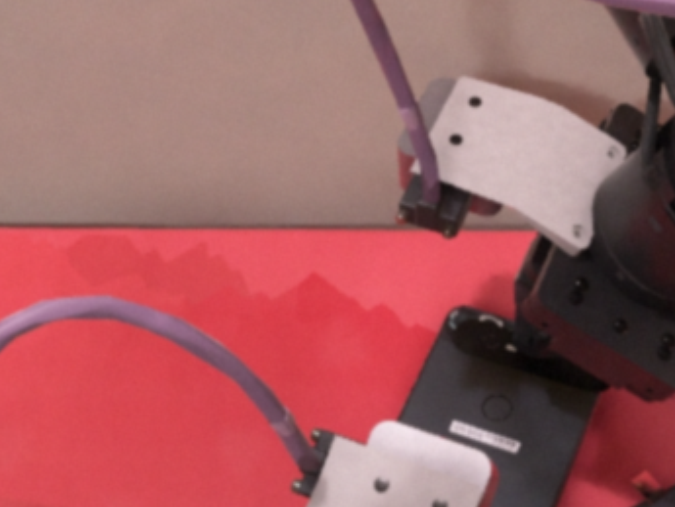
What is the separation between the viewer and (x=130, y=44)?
596 mm

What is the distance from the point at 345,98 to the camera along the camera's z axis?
61.2cm

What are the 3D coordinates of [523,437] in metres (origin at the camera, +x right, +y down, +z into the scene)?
(0.077, 0.077, 0.576)

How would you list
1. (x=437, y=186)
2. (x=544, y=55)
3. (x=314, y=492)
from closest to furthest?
(x=314, y=492) < (x=437, y=186) < (x=544, y=55)

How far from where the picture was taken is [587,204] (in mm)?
495

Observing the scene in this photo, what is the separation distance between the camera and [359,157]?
2.111 ft

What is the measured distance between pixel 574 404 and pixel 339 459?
0.168 meters

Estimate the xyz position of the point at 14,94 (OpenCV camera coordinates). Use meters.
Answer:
(-0.142, -0.070, 0.628)

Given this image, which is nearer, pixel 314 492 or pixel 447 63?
pixel 314 492

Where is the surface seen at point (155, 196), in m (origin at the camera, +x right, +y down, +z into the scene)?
(-0.087, -0.027, 0.680)

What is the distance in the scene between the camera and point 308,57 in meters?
0.593

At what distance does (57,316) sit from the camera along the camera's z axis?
36.2 centimetres

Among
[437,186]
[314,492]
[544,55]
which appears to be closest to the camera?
[314,492]

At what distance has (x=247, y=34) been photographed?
1.919 feet

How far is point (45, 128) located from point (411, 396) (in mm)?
207

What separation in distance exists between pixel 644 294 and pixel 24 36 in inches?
11.17

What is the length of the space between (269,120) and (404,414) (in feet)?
0.476

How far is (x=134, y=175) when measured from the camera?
668mm

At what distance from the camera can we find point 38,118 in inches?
25.19

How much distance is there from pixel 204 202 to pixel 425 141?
22.9cm

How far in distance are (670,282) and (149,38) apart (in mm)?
246

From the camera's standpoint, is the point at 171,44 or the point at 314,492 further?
the point at 171,44
